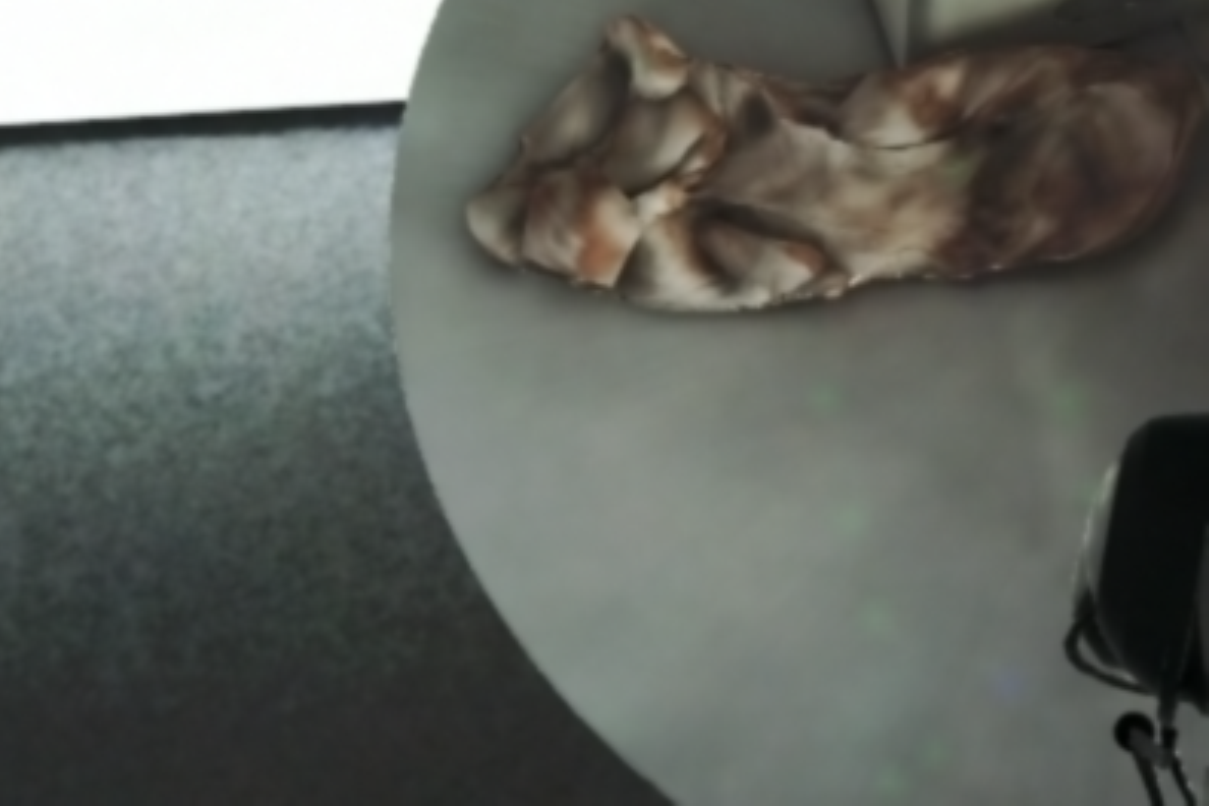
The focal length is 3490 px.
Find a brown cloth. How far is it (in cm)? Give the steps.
Position in the image: (868, 169)
Endpoints: (519, 154), (1172, 199)
Size in pixels = √((1172 − 519)² + (199 − 154)²) = 655 px
True size ≈ 41.5 cm
Depth = focal length × true size / size in pixels = 3490 × 41.5 / 655 = 221.1 cm
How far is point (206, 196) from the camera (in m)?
3.168
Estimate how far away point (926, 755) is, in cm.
207.1
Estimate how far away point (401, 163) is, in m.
2.299
